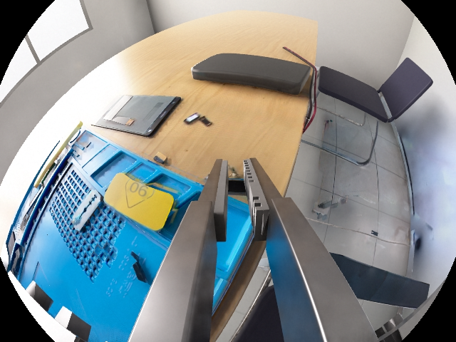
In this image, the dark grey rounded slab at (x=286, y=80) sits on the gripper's right.
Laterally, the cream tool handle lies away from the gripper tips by 22.5 centimetres left.
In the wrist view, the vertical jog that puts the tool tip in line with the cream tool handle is 1.7 centimetres up.
